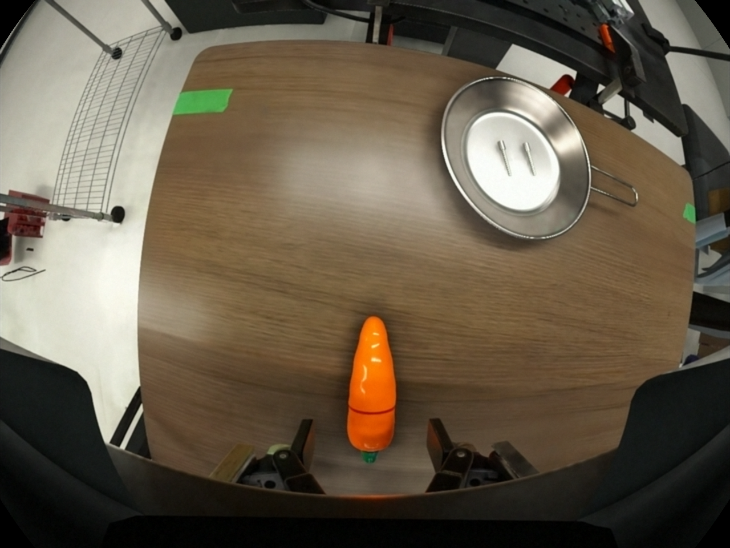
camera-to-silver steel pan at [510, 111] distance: 205 millimetres
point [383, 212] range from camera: 210 millimetres
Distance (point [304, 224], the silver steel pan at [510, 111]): 197 millimetres
